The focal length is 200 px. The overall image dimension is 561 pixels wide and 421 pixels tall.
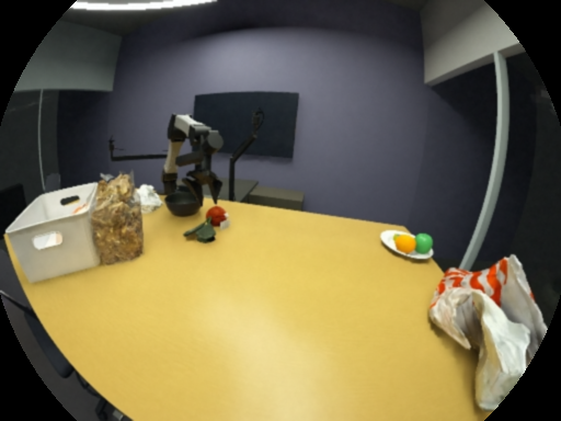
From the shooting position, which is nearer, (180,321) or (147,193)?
(180,321)

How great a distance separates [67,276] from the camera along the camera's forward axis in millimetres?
295

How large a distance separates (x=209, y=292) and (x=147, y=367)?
0.711ft

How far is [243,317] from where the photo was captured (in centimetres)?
34.4

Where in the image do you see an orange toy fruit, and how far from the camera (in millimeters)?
(405, 241), 581 millimeters

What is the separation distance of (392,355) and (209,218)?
2.105 ft

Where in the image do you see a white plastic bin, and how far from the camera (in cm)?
(65,254), 29.1 cm

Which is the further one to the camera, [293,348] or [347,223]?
[347,223]

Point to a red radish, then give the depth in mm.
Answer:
[215, 218], 672 mm

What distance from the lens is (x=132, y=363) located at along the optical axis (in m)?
0.192

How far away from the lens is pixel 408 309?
1.196 feet

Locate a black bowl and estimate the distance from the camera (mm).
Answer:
(187, 209), 718 mm

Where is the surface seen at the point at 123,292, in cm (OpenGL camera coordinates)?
(-35.1, -18.2, -32.9)

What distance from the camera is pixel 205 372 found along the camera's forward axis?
0.725ft

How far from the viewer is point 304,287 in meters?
0.443

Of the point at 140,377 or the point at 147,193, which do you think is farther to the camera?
the point at 147,193

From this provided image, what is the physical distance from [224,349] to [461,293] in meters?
0.456

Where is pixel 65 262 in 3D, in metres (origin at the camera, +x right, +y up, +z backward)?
(-0.556, -0.134, -0.293)

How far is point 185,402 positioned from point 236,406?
7.1 cm

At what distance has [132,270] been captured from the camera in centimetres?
40.3

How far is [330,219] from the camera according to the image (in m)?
0.867
